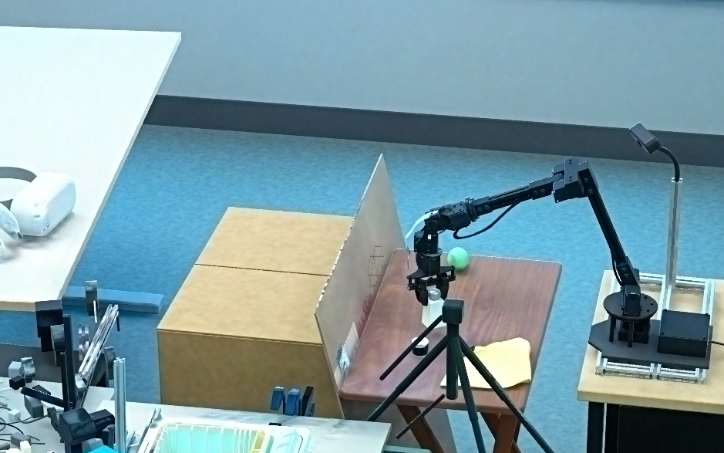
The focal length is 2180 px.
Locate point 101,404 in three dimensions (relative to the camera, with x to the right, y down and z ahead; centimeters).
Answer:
(-46.7, 31.9, 390.1)

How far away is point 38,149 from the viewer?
492.8 centimetres

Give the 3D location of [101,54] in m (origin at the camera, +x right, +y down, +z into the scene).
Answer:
(-0.655, -0.432, 5.459)

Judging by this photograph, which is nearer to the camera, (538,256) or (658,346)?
(658,346)

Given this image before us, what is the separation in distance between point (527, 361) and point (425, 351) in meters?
0.20

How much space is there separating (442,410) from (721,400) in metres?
0.90

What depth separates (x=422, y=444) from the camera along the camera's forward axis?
4.19 meters

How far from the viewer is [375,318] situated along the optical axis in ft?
13.92

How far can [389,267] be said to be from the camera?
444.0cm

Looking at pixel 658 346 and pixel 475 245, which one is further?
pixel 475 245

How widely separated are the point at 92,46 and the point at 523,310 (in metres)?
1.71

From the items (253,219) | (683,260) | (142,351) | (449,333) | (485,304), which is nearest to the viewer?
(449,333)

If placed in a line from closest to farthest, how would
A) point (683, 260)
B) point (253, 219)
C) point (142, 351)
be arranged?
1. point (253, 219)
2. point (142, 351)
3. point (683, 260)

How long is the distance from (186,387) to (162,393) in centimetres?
5.3

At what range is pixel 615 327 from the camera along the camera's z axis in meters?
4.19

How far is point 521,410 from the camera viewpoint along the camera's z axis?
3.94 meters

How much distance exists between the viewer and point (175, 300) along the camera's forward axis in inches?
169.80

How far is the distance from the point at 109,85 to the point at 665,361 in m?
1.78

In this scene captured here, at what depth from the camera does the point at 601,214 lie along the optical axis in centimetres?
404.6

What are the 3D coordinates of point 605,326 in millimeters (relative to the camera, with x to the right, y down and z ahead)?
(469, 193, 4198)

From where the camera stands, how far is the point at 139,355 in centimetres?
553.0

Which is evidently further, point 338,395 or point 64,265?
point 64,265

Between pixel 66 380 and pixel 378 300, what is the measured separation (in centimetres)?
77.8
